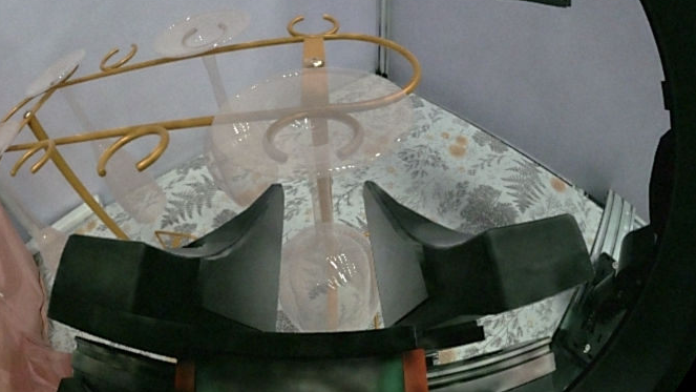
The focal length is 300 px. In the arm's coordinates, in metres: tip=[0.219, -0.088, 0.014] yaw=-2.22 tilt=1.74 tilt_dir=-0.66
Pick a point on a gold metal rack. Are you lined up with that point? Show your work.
Gold metal rack: pixel (310, 52)
Where the gripper would land if lowered vertically: (327, 223)
Offset right in the picture ≈ -0.003 m
Offset up in the picture ≈ 0.055 m
Picture right, in the arm's axes = (cos(yaw), sin(yaw)) = (cos(-2.22), sin(-2.22)) = (-0.605, -0.797)
Picture up, in the arm's axes = (-sin(yaw), cos(yaw)) = (0.797, -0.605)
Move = offset right * picture right + offset up * picture up = -0.003 * (-0.605, -0.797) + 0.055 * (0.797, -0.605) = (0.046, -0.031) m
New position = tip + move = (0.219, -0.088) + (0.046, -0.031) = (0.265, -0.119) m
Length of the move = sqrt(0.046^2 + (-0.031)^2) = 0.055 m
Lined up (within 0.02 m)? 0.055 >= 0.02, so no
